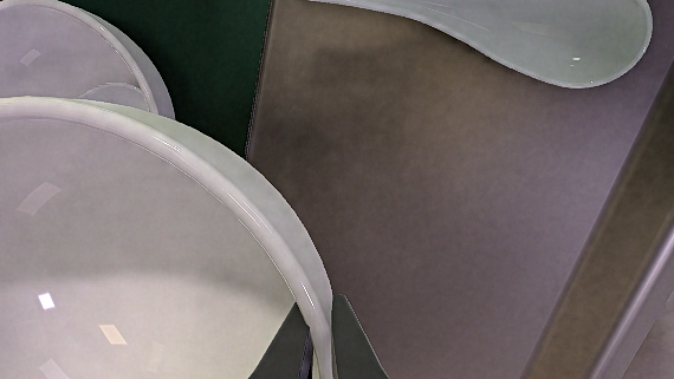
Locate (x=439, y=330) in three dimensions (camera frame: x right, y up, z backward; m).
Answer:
(0.050, -0.069, -0.222)

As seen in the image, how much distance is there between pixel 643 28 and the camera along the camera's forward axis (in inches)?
5.98

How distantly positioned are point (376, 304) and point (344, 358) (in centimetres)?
15.3

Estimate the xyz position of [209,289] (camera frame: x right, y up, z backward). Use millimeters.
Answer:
(-40, -32, -146)

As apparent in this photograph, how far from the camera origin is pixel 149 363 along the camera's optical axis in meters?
0.153

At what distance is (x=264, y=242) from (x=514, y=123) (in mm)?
136

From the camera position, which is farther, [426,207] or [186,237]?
[426,207]

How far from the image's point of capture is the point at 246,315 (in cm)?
14.4

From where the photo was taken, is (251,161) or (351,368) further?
(251,161)

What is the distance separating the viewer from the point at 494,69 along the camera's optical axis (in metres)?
0.179

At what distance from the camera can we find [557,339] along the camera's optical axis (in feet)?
0.678

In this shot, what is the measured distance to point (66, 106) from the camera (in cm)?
8.5

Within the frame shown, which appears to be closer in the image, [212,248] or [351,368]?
[351,368]

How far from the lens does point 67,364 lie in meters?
0.147

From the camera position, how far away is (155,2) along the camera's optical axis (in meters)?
0.244

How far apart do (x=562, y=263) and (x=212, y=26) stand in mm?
207

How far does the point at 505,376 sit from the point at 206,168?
20.0 cm
